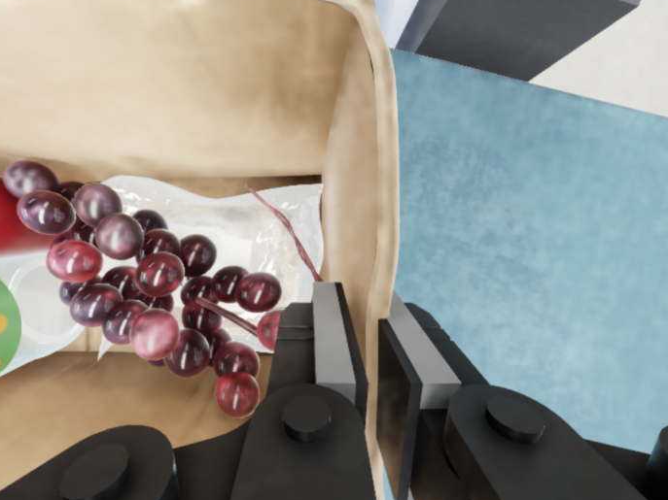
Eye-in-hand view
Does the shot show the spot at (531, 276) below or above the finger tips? above
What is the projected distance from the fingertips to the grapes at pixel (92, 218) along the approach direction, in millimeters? about 63 millimeters
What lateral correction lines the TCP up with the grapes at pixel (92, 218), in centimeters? left by 9.8 centimeters
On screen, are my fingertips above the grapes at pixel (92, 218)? no
